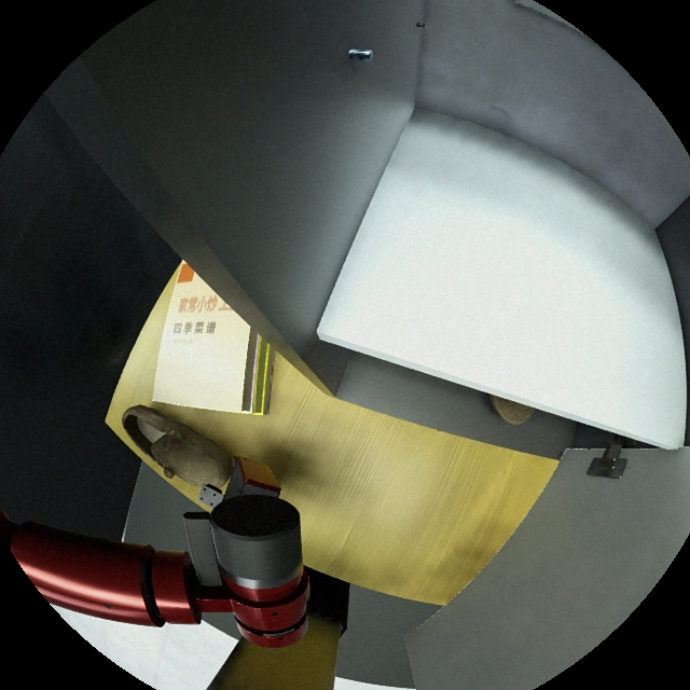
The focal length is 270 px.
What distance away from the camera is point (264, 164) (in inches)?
2.00

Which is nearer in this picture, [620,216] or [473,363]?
[473,363]

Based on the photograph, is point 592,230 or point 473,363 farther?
point 592,230

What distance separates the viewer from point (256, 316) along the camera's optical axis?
0.084 meters

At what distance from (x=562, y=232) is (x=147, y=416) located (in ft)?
2.074

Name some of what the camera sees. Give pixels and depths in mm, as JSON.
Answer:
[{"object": "yellow green book", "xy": [261, 357], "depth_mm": 420}, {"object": "brown slipper", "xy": [179, 446], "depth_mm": 382}, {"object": "white shelf board", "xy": [561, 311], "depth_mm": 140}]

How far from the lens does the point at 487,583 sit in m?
0.211

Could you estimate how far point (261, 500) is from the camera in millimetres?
155

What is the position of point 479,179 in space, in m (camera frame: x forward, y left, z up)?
(0.175, -0.111, 0.136)

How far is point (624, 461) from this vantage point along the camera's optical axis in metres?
0.160

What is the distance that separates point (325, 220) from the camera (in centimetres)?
10.2

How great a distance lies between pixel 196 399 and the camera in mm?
349

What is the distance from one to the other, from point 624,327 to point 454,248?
6.41 inches

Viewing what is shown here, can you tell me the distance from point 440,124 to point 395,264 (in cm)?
20.0

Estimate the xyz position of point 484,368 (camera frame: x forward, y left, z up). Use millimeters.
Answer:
(133, -76, -13)

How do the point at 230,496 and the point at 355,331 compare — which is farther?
the point at 230,496

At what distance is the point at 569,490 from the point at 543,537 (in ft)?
0.223

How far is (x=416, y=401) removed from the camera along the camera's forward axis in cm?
32.4
